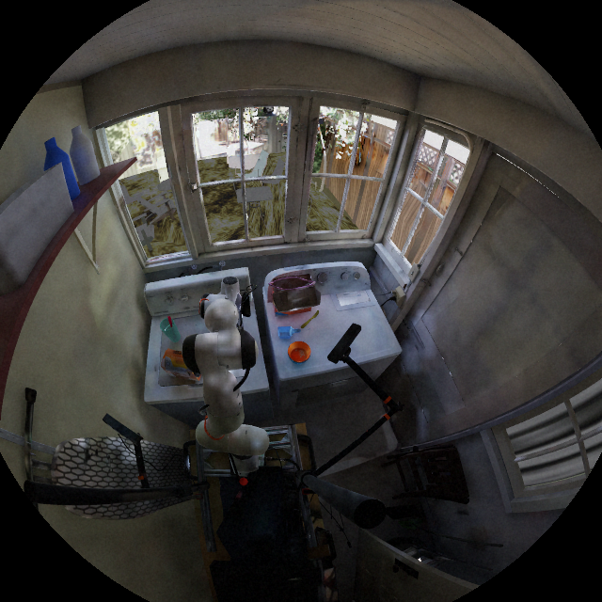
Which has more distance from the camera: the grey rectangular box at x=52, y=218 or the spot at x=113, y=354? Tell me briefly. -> the spot at x=113, y=354
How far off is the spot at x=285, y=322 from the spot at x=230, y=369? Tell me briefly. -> Close to 762 millimetres.
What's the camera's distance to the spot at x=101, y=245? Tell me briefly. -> About 813 millimetres.
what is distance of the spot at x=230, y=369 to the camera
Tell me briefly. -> Looks like 591 millimetres.
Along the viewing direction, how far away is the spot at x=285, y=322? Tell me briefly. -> 1344 millimetres, roughly.
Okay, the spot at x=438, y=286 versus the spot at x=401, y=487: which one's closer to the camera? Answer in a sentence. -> The closer one is the spot at x=438, y=286.
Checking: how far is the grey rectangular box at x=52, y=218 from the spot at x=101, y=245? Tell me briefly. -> Roughly 641 millimetres.
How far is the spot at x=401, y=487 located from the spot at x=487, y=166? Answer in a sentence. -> The distance is about 2286 millimetres.
